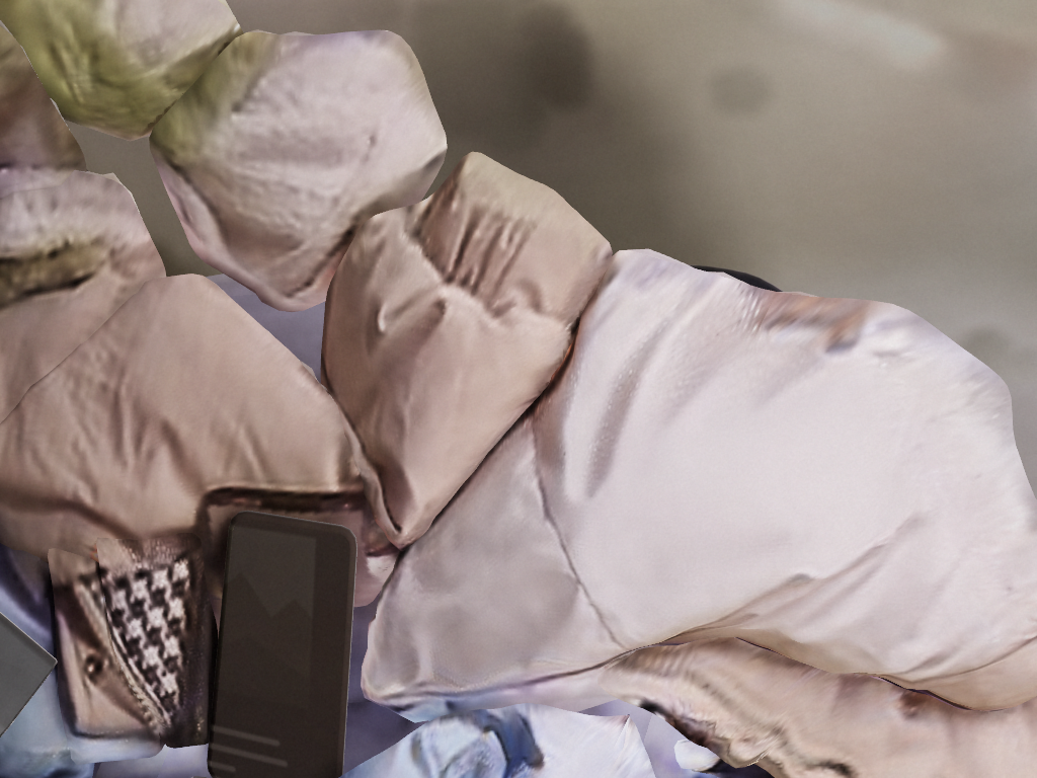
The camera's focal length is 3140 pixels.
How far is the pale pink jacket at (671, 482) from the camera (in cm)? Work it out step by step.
True span ≈ 25.1 cm
Edges: (459, 487), (1026, 476)
Span in the image = √((1026 - 459)² + (487 - 476)²) = 567 px
Depth = focal length × true span / span in the image = 3140 × 25.1 / 567 = 139.0 cm
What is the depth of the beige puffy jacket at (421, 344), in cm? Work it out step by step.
True span ≈ 13.5 cm
Edges: (345, 436), (551, 189)
Span in the image = √((551 - 345)² + (436 - 189)²) = 322 px
Depth = focal length × true span / span in the image = 3140 × 13.5 / 322 = 131.6 cm
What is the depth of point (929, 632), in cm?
132.6
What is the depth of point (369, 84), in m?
1.343
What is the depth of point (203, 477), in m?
1.314
